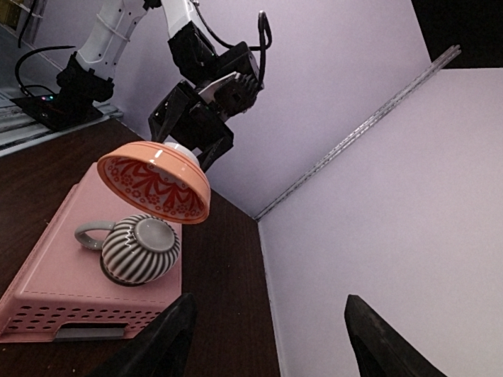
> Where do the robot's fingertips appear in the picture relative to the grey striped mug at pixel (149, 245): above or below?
The robot's fingertips appear below the grey striped mug at pixel (149, 245) in the picture.
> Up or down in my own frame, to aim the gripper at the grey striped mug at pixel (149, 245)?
To aim directly at the grey striped mug at pixel (149, 245), the end effector must shift, in its own frame, down.
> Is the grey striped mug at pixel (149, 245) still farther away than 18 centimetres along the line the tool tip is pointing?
No
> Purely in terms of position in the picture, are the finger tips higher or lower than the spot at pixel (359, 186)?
In the picture, the finger tips appear lower than the spot at pixel (359, 186).
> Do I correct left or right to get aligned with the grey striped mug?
Left, that's it.
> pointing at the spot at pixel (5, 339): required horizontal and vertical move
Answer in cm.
Correction is 30.1 centimetres to the left and 15.7 centimetres down.
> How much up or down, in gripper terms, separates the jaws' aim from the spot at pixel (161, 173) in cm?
About 0.8 centimetres up.
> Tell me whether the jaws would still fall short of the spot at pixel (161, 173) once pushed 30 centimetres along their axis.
No
